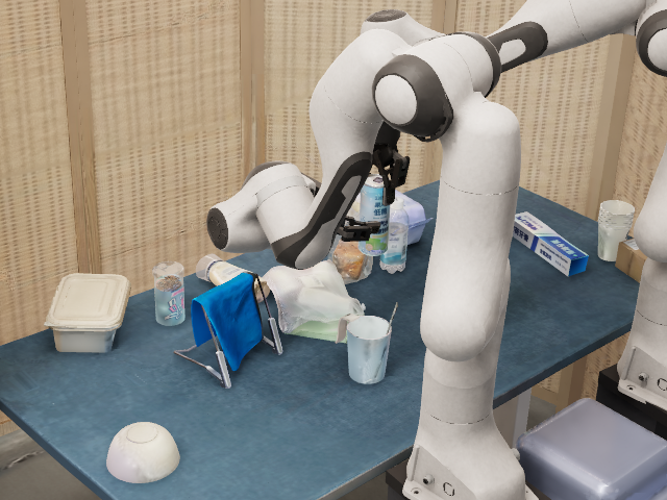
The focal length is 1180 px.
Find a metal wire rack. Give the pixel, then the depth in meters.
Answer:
[223,370], 2.098 meters

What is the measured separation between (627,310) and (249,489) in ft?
3.056

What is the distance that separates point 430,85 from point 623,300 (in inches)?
41.64

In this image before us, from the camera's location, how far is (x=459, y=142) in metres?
1.578

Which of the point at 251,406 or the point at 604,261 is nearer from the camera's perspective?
the point at 251,406

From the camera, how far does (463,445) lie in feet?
5.850

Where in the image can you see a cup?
[368,355]

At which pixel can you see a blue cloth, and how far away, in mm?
(239, 332), 2164 mm

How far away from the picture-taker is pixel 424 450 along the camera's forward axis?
181.1 centimetres

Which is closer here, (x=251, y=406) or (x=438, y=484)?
(x=438, y=484)

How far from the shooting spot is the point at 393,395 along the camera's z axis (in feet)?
6.908

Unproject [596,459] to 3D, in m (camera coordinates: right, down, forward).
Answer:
(0.430, 0.343, 1.911)

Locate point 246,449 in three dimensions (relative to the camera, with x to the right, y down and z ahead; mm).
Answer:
(-145, 332, 1959)

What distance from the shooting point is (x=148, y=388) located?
210.5 centimetres

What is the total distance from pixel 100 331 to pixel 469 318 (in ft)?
2.690

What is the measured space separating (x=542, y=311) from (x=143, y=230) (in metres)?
1.220

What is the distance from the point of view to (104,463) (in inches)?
75.55

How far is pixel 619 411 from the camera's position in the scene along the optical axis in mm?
2156

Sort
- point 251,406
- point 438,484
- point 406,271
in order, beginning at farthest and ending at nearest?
point 406,271
point 251,406
point 438,484

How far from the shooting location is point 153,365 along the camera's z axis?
7.115 ft
